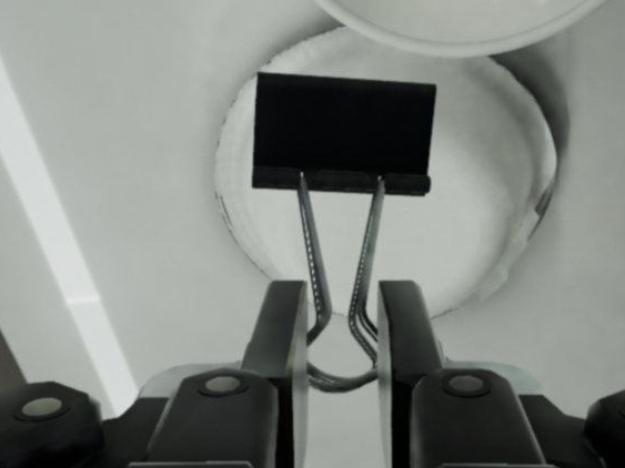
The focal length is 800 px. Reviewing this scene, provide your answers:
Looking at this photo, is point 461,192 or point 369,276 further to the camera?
point 461,192

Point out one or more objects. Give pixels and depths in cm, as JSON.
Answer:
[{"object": "small black binder clip", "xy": [309, 131], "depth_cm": 14.2}]

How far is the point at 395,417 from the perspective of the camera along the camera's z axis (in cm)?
9.9

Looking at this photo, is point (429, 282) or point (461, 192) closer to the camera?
point (461, 192)

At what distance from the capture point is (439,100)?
1.004 ft

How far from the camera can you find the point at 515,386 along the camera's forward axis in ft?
0.328

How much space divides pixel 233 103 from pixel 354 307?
8.24 inches

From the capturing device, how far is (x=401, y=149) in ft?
0.474

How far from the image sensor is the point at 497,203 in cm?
31.6

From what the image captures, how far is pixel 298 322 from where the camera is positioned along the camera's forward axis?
0.376 ft

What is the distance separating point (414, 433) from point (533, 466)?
1.9 cm

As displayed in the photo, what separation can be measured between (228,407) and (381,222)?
9.52 inches

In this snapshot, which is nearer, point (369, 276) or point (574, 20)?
point (369, 276)

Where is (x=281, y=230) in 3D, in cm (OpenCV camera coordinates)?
(-1.3, -0.2, 32.9)

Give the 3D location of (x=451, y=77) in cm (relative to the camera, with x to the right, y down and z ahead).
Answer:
(5.5, -6.2, 31.4)

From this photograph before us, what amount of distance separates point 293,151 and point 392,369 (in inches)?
2.20

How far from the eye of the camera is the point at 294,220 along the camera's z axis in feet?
1.067

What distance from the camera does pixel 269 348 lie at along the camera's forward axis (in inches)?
4.19
